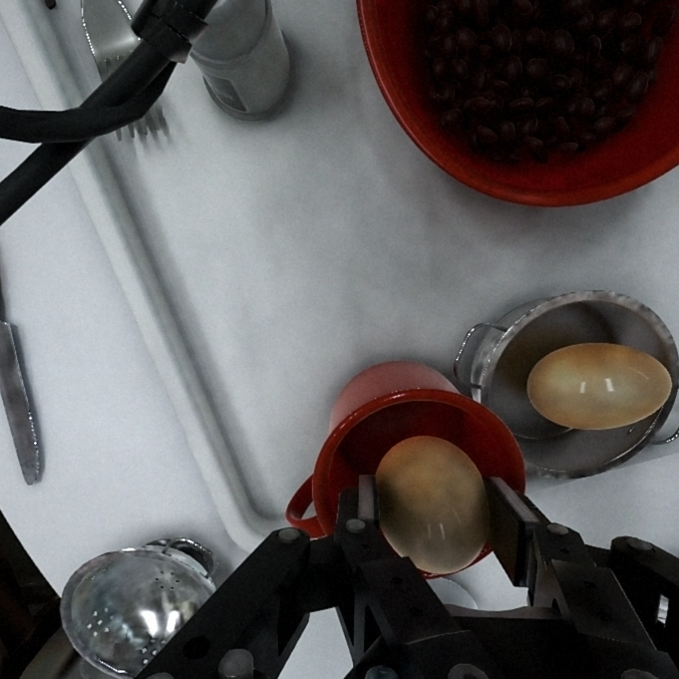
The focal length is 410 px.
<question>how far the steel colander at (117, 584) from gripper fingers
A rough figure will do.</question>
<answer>~23cm</answer>
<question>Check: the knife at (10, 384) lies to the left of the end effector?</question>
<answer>Yes</answer>
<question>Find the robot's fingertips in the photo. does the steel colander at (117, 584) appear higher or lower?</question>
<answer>Lower</answer>
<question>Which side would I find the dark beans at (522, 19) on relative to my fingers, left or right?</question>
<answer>Right</answer>
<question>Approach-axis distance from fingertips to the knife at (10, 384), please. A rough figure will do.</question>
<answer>~9cm</answer>
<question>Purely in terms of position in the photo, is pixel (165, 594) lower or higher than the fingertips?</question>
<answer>Lower</answer>
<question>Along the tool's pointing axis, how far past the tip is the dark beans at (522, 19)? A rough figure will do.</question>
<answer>~5cm</answer>
